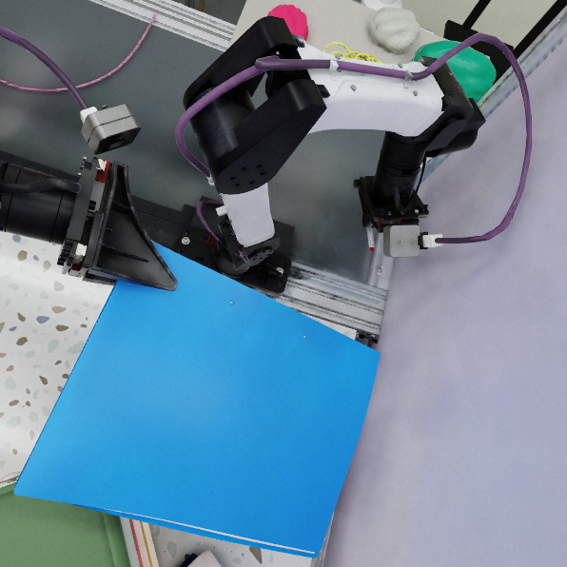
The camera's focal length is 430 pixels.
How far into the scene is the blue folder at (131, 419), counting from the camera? 15.1 inches.
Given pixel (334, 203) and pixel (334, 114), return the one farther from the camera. Pixel (334, 203).
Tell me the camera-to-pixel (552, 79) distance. 20.2 inches.
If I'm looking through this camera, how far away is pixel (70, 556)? 16.3 inches.
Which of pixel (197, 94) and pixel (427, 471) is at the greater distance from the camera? Pixel (427, 471).
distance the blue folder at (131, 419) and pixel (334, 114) 12.8 inches.
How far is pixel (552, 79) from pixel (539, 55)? 2.0 inches.
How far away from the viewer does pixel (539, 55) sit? 21.3 inches.
